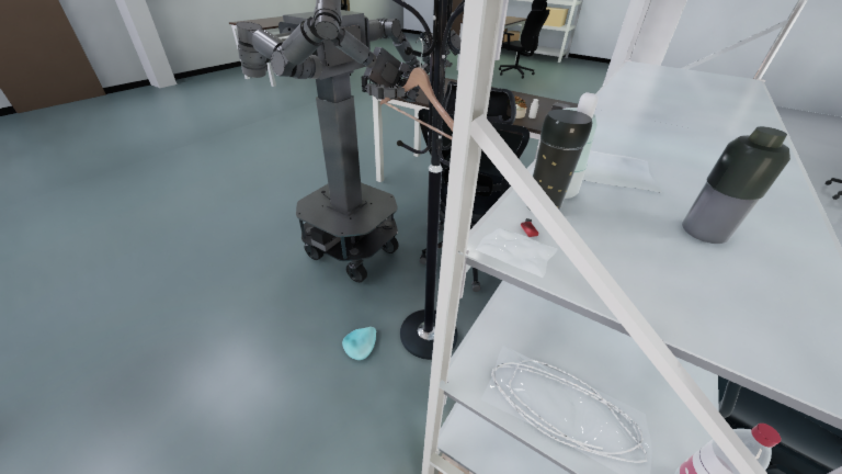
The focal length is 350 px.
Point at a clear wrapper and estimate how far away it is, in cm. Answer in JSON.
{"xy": [532, 251], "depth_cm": 61.9}
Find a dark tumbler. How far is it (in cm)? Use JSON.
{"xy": [562, 128], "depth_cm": 60.2}
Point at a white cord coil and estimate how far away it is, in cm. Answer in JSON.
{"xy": [571, 426], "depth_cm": 79.4}
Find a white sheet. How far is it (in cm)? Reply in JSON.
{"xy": [607, 169], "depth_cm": 88.8}
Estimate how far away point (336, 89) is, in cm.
164.6
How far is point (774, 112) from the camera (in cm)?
130.0
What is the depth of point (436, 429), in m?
1.062
